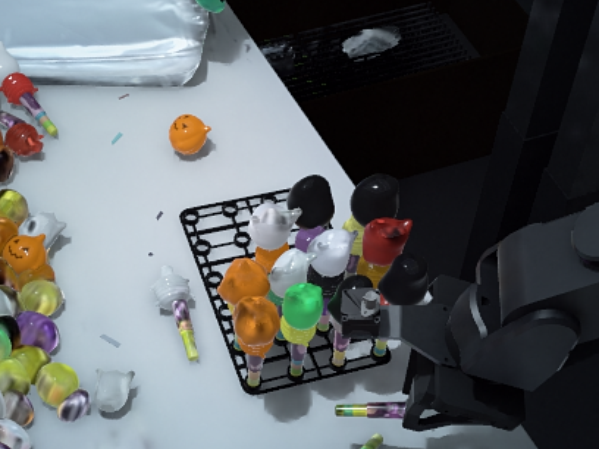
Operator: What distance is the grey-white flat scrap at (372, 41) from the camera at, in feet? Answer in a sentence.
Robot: The grey-white flat scrap at (372, 41) appears at a camera distance of 5.9 feet.
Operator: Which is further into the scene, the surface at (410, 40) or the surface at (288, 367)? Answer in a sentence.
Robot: When the surface at (410, 40) and the surface at (288, 367) are compared by camera distance, the farther is the surface at (410, 40).
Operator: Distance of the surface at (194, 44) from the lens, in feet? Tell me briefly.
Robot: The surface at (194, 44) sits 4.2 feet from the camera.
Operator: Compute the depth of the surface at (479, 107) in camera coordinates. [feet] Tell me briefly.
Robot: The depth at the surface at (479, 107) is 6.1 feet.
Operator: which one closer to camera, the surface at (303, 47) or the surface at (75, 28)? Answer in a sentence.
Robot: In the comparison between the surface at (303, 47) and the surface at (75, 28), the closer to the camera is the surface at (75, 28).
